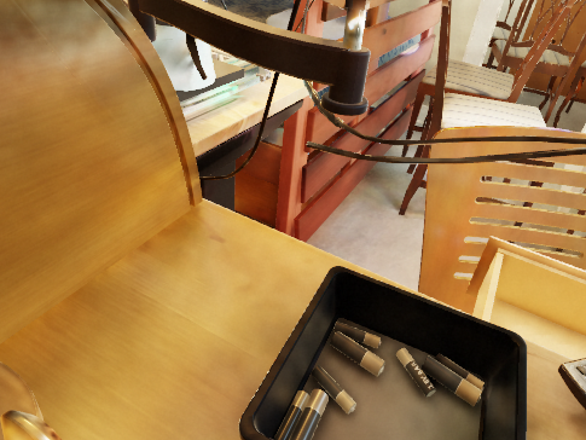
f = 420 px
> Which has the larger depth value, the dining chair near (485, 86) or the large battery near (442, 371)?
the dining chair
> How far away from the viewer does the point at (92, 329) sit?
381 mm
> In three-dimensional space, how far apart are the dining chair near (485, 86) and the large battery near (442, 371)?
2045 mm
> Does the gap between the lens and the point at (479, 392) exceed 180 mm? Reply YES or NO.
YES
